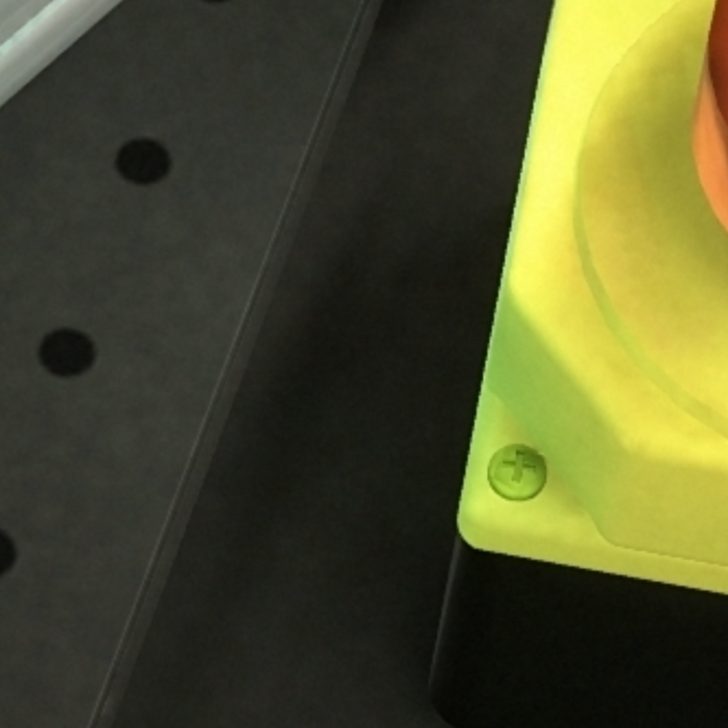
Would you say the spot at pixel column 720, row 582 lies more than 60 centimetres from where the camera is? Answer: No.
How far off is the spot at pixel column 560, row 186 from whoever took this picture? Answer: Maybe 46.7 centimetres.
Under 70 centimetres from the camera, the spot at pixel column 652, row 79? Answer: Yes.
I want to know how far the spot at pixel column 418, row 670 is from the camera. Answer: Around 51.7 centimetres.
